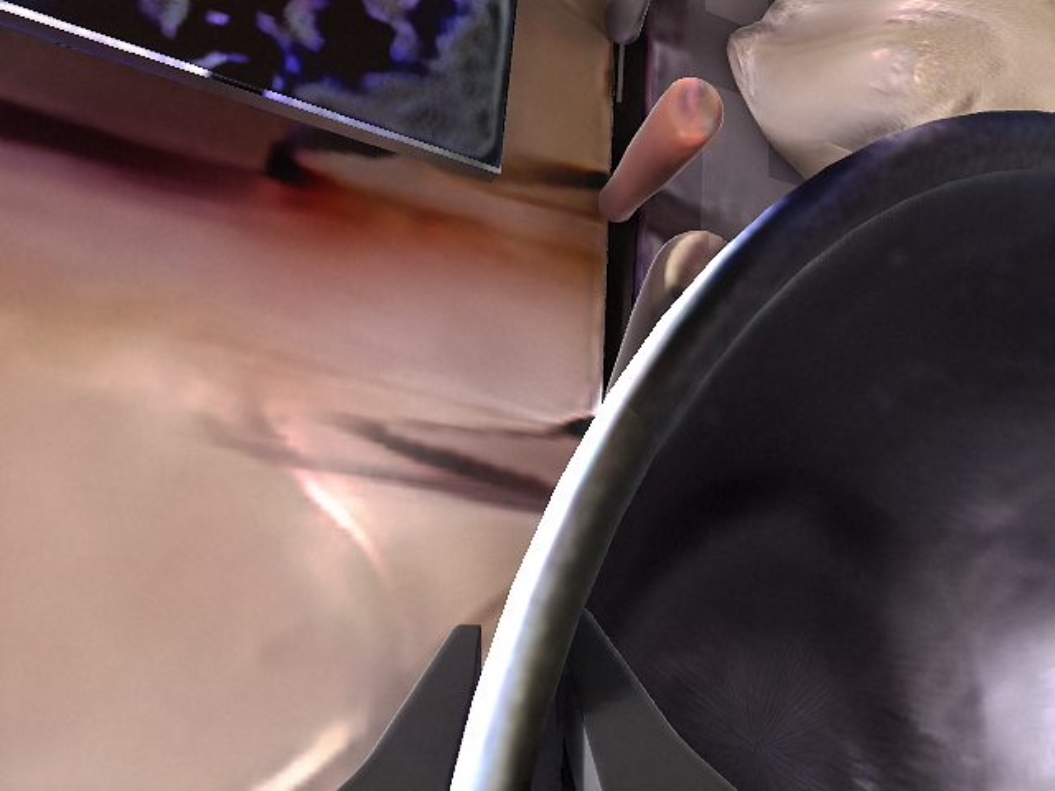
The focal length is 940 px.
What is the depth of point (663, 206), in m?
0.348
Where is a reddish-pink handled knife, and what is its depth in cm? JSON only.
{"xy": [693, 98], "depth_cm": 26.3}
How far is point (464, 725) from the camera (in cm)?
8.4
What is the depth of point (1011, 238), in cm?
13.3
